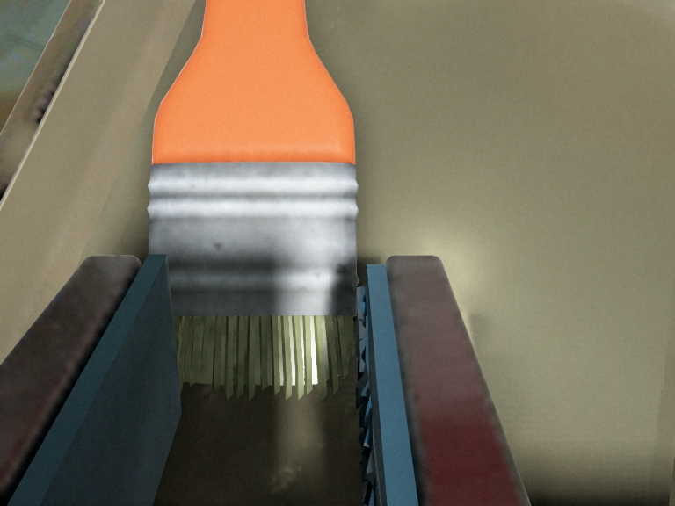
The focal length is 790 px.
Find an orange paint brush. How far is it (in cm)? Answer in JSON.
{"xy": [249, 299], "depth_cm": 12.8}
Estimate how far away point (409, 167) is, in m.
0.14
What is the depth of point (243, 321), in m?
0.13
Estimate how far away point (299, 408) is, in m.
0.12
